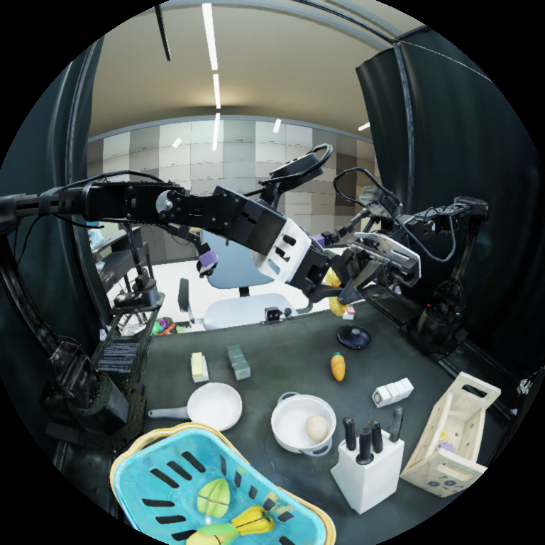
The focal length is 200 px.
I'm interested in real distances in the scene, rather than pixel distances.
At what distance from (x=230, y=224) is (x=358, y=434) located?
43.7 cm

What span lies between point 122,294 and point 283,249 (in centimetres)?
81.9

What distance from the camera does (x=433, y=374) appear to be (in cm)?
38.0

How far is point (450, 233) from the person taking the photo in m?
0.538

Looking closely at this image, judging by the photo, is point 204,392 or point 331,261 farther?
point 204,392

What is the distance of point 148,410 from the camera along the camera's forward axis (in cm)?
31.4

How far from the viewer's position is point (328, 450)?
23.0 cm

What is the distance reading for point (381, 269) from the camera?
24.9cm

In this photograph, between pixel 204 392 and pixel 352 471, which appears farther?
pixel 204 392

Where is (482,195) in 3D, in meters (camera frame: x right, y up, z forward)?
(0.695, 0.254, 0.362)

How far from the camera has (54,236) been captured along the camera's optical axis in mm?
295

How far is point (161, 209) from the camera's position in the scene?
0.157 m

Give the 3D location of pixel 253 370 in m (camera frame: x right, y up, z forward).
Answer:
(-0.047, -0.248, 0.464)

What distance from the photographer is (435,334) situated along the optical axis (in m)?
0.442

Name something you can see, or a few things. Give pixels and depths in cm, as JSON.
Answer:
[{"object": "toy kitchen knife", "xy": [375, 428], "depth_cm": 16.5}, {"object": "white toy frying pan", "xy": [210, 403], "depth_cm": 36.0}, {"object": "white toy knife block", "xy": [369, 477], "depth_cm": 13.6}, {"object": "wooden box", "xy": [452, 404], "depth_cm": 24.4}]

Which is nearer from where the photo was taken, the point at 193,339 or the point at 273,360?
the point at 273,360

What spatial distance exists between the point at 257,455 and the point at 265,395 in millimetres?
147

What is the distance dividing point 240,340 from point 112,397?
0.393 metres
